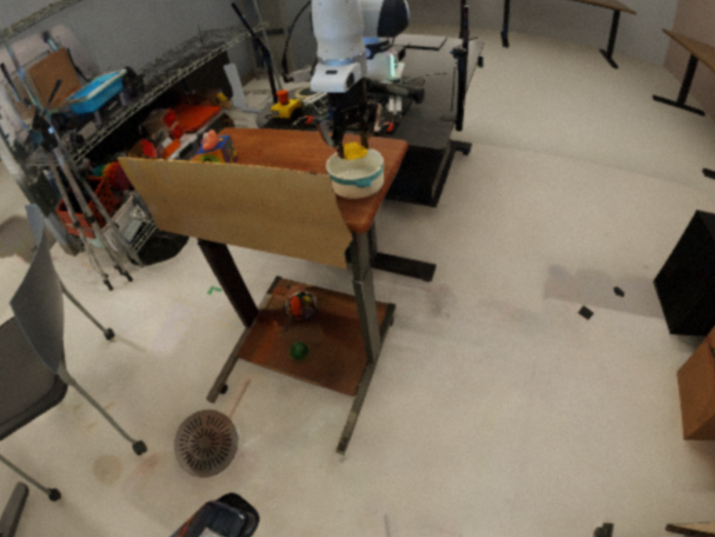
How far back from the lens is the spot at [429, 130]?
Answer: Maybe 1082 millimeters.
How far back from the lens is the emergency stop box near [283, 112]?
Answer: Maybe 1161 millimeters.
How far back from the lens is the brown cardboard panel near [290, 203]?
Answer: Maybe 721 millimeters.
